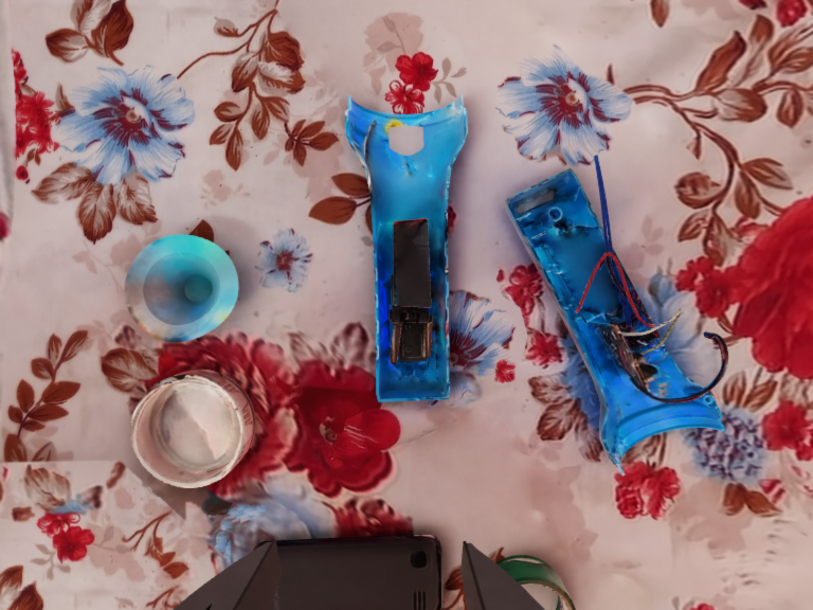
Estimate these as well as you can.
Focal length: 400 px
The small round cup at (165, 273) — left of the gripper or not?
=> Yes.
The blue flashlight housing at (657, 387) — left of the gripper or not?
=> No.
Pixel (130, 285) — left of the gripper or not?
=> Yes.
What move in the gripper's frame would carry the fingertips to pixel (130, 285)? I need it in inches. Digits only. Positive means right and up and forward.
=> (-5, 1, 5)
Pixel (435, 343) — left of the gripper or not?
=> No.
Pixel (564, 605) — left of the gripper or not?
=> No.
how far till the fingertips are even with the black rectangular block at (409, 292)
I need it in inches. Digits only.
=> 5
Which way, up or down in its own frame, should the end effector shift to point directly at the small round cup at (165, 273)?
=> up
